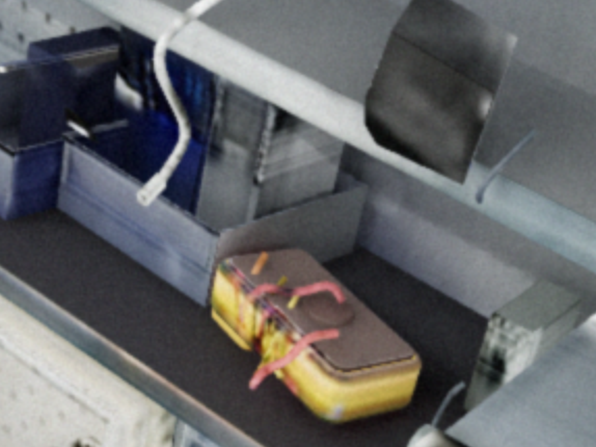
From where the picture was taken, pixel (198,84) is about 114 centimetres away.
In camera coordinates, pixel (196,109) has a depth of 115 centimetres.
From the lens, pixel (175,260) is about 111 centimetres away.
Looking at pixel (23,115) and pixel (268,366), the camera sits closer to pixel (268,366).
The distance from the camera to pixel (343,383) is 96 centimetres.
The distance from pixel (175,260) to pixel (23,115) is 23 centimetres.
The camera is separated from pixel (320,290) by 102 centimetres.
